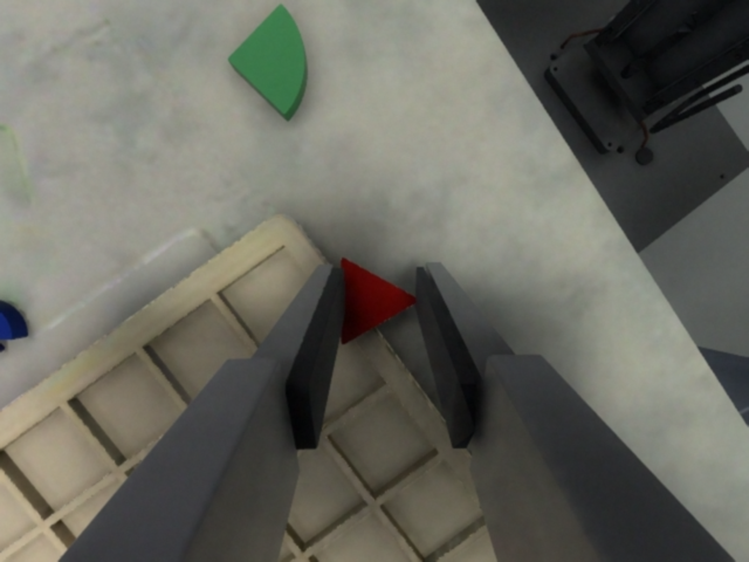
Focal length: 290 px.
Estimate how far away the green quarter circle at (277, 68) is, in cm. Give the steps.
Real size ≈ 2.1 cm
Endpoints: (256, 91), (302, 43)
Apparent size = √((302 − 256)² + (91 − 43)²) = 66 px
Depth = focal length × real size / apparent size = 290 × 2.1 / 66 = 9.2 cm
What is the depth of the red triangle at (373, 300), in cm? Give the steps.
Real size ≈ 2.0 cm
Endpoints: (345, 300), (416, 300)
Apparent size = 416 − 345 = 71 px
Depth = focal length × real size / apparent size = 290 × 2.0 / 71 = 8.2 cm
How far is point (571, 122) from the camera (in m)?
0.471
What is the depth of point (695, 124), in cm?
47.7
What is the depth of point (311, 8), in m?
0.096
